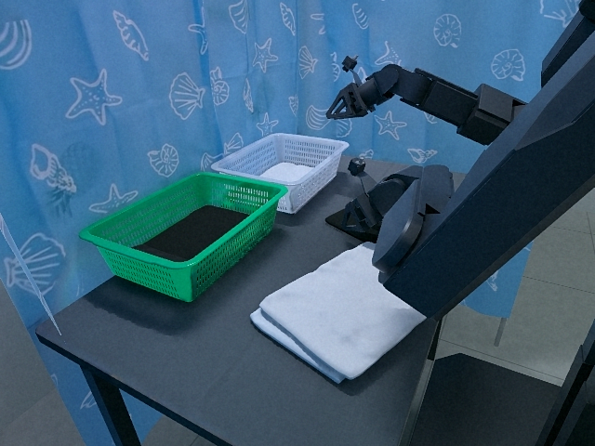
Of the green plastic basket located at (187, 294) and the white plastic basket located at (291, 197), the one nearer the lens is the green plastic basket.
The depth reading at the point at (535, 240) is two thousand one hundred seventy-nine millimetres.
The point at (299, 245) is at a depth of eight hundred forty-nine millimetres.
